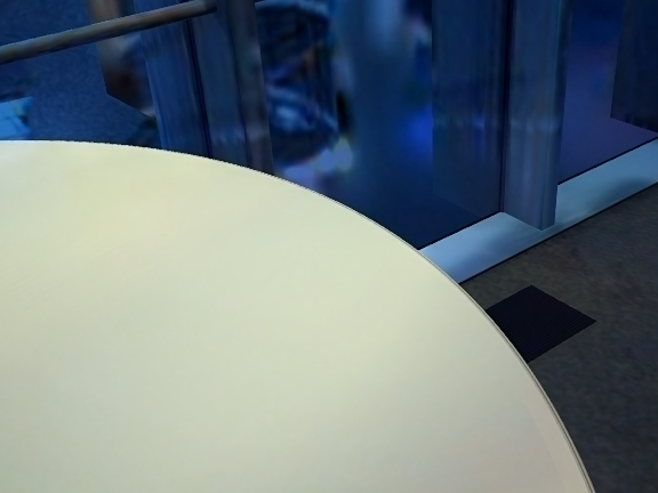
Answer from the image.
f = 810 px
Q1. Who is nearer to the camera, the point at [221, 151] or the point at [59, 485]? Answer in JSON.
A1. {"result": "point at [59, 485]"}

Q2. Compute the depth difference, the point at [639, 377] minus the point at [472, 393]. Report lengths in mm. Answer in JSON.
A2. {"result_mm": 1554}

Q3. Between the point at [59, 485] and the point at [632, 366], what's the distance? Report lengths in mm. Answer in JSON.
A3. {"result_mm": 1839}

Q4. What's the distance from my viewpoint to the point at [51, 417]? Report lengths in mm. Answer in JSON.
A4. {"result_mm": 385}

Q5. Nearer to camera: the point at [632, 366], or the point at [481, 313]? Answer in JSON.
A5. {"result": "point at [481, 313]"}

Q6. What's the spatial distance between the point at [221, 151] and the point at [51, 417]? Report lengths in mm. Answer in JSON.
A6. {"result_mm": 1498}

Q7. Length of the straight line joining the point at [472, 393] and the point at [639, 377]? Report lengths in mm. Answer in JSON.
A7. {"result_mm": 1712}

